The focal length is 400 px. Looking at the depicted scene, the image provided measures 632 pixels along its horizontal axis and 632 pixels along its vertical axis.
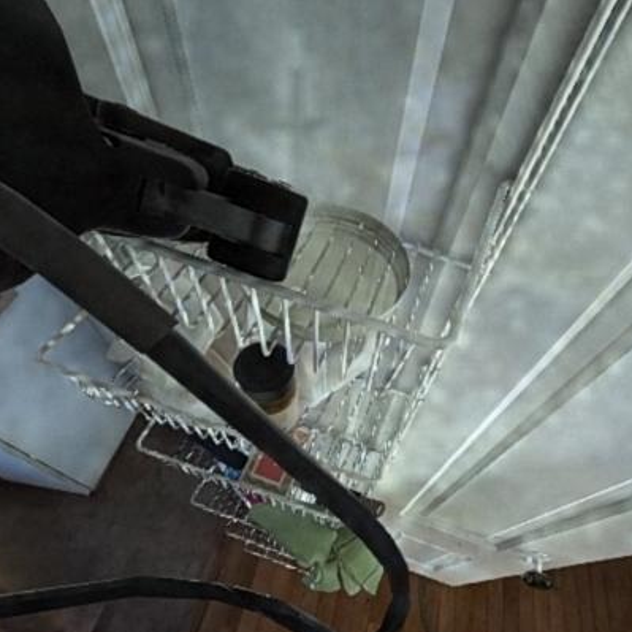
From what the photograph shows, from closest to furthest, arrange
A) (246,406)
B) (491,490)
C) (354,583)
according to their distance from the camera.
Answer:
(246,406), (491,490), (354,583)

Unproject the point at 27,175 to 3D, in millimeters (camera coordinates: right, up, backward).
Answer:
(-50, 26, -86)

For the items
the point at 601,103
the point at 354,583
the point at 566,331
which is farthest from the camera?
the point at 354,583

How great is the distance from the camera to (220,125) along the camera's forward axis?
0.264m

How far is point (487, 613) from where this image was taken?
126.1 centimetres

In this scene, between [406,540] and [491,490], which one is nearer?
[491,490]

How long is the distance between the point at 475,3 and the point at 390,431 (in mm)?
447

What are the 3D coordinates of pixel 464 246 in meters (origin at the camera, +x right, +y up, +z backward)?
(0.099, 0.045, -0.241)

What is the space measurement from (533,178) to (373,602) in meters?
1.544

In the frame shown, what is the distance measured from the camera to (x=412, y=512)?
2.587 ft

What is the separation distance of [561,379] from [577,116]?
226mm

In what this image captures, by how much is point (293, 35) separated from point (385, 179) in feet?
0.272

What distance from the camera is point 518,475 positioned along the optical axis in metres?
0.463

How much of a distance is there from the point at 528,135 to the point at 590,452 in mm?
346

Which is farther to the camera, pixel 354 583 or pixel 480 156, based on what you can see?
pixel 354 583

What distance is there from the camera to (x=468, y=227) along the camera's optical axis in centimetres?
23.0

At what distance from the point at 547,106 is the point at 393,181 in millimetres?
92

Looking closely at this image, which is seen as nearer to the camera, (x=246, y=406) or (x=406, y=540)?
(x=246, y=406)

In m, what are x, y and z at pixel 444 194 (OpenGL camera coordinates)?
(0.081, 0.074, -0.231)

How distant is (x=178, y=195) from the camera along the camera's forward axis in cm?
11.4

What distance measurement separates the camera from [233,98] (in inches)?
9.65

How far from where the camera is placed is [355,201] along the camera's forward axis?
25.9 centimetres

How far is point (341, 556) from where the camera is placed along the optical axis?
676 mm
